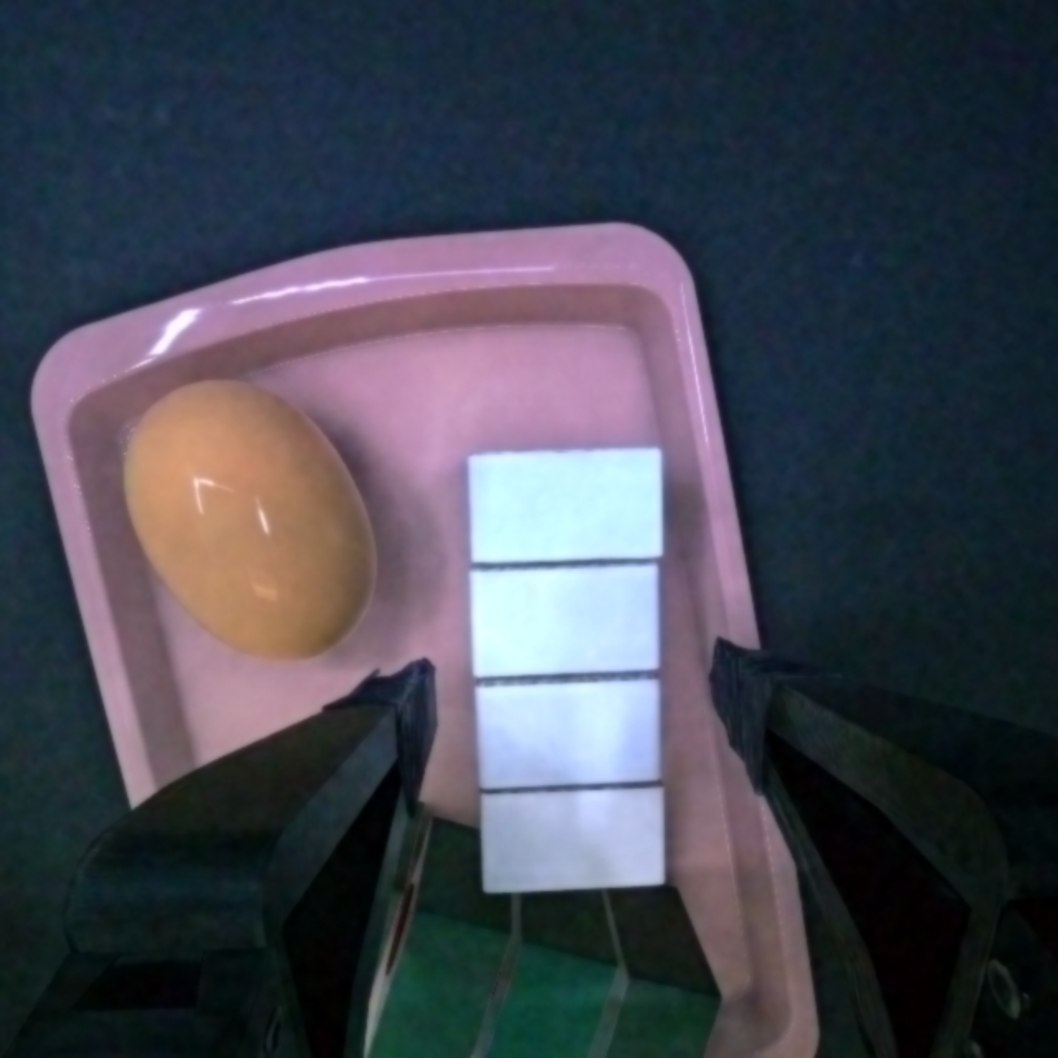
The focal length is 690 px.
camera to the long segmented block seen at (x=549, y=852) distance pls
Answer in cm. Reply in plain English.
The camera sees the long segmented block seen at (x=549, y=852) at a depth of 13.7 cm.
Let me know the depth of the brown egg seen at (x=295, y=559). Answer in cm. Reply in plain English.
From where the picture was taken, the brown egg seen at (x=295, y=559) is about 12.7 cm away.
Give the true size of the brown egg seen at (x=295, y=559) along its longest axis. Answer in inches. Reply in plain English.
The actual length of the brown egg seen at (x=295, y=559) is close to 2.3 in.
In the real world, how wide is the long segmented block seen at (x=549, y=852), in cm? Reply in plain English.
The long segmented block seen at (x=549, y=852) is roughly 2.1 cm across.
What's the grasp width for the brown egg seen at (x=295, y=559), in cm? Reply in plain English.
The span of the brown egg seen at (x=295, y=559) from edge to edge is 4.0 cm.
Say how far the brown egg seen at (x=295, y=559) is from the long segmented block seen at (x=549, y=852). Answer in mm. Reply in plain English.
In the real scene, the brown egg seen at (x=295, y=559) and the long segmented block seen at (x=549, y=852) are separated by 76 mm, point to point.
